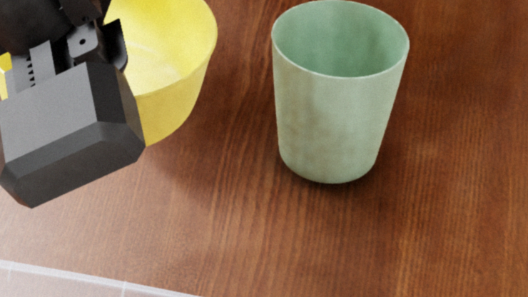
Let's figure out how wide the green cup at (334, 52) is.
Answer: 6.8 cm
Along its longest axis, how long is the green cup at (334, 52)?
Answer: 10.3 cm
